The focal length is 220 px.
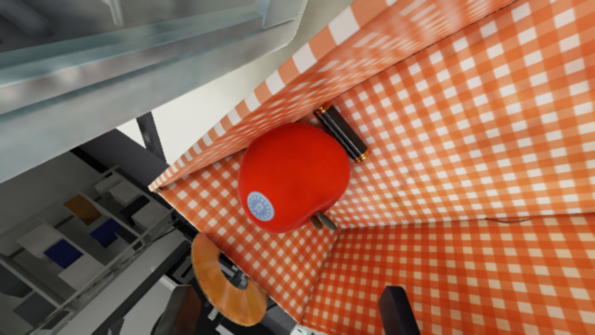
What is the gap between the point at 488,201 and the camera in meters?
0.147

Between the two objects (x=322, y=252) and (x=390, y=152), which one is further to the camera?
(x=322, y=252)

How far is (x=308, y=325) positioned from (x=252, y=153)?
162 millimetres

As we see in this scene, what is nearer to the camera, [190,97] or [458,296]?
[458,296]

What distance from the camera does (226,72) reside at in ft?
0.275

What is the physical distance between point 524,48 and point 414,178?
0.089m

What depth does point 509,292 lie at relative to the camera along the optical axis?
0.125 metres

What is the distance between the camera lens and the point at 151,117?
0.298 meters

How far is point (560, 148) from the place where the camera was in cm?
11.3

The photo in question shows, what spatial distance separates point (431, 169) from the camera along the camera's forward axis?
5.98 inches

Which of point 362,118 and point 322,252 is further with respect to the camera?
point 322,252

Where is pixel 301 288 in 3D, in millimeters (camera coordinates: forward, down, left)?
(207, 112, -4)

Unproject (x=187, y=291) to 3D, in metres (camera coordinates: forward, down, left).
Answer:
(0.094, 0.053, 0.047)

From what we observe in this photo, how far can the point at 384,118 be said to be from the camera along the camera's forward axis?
5.74 inches

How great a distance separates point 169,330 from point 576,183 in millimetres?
206

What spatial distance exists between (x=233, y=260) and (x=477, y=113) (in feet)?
0.620

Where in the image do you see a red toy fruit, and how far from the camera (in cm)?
(287, 184), 12.6 cm

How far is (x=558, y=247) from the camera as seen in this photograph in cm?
12.3

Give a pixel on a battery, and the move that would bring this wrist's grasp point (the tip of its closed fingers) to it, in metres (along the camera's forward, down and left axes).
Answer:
(322, 112), offset (0.036, -0.088, -0.020)
